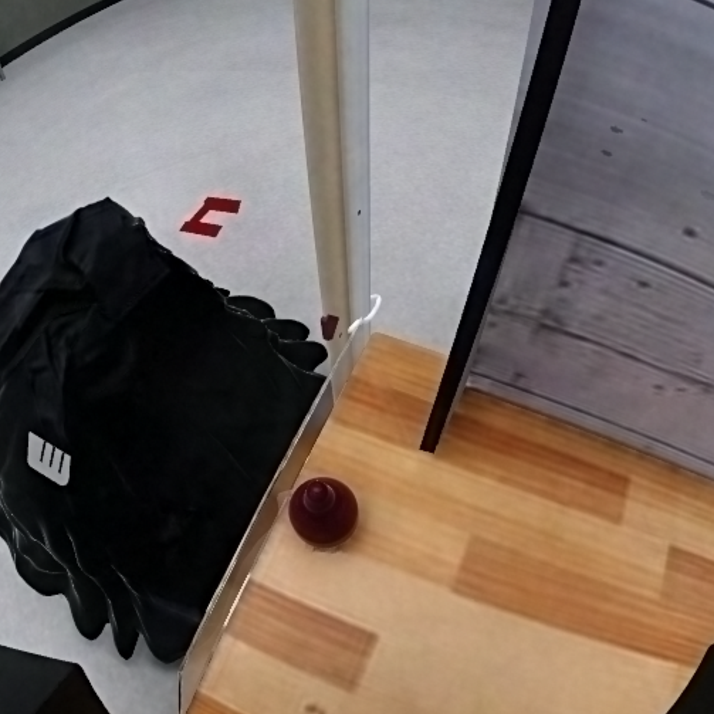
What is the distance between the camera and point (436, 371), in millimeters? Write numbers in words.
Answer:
Two hundred sixty-three millimetres.
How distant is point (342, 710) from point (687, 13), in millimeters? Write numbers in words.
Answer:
Two hundred sixty-seven millimetres.
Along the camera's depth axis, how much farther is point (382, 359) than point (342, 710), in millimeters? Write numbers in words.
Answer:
One hundred two millimetres.
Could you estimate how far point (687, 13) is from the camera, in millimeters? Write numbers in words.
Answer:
Eighty-four millimetres.
